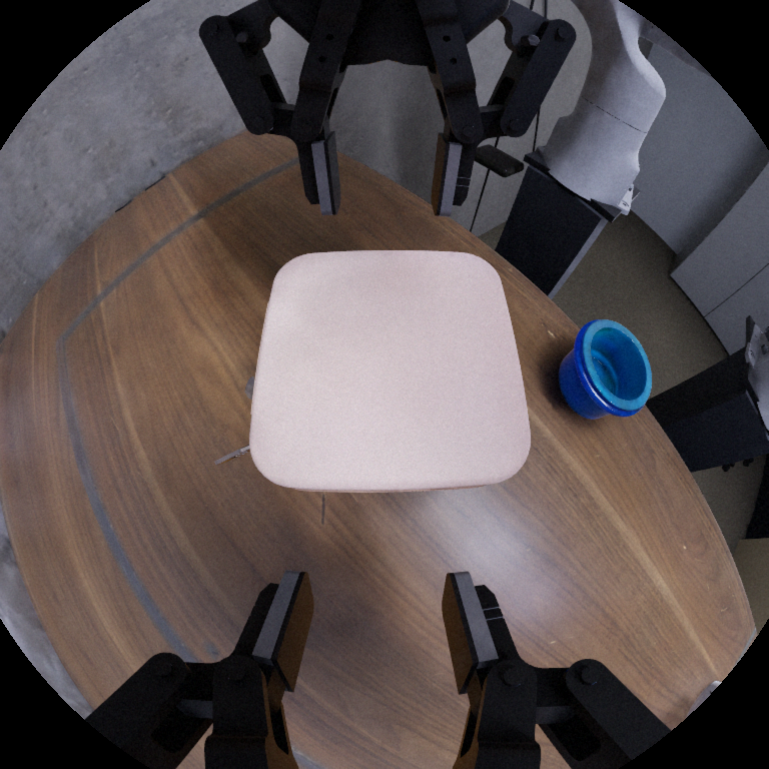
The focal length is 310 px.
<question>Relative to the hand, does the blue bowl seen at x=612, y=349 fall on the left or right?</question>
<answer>right</answer>
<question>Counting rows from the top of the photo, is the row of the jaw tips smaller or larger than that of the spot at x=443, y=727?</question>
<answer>smaller</answer>
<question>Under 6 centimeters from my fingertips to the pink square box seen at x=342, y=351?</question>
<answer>nope</answer>
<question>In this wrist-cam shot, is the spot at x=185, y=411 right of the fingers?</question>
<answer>nope</answer>
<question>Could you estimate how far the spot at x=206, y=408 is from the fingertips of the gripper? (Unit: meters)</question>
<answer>0.212 meters</answer>
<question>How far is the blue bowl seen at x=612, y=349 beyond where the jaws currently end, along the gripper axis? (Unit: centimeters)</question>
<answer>15.2 centimeters</answer>
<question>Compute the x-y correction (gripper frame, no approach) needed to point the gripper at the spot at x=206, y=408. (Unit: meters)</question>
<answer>0.146 meters left and 0.024 meters up</answer>
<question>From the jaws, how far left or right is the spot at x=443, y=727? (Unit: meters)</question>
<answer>0.050 meters right</answer>
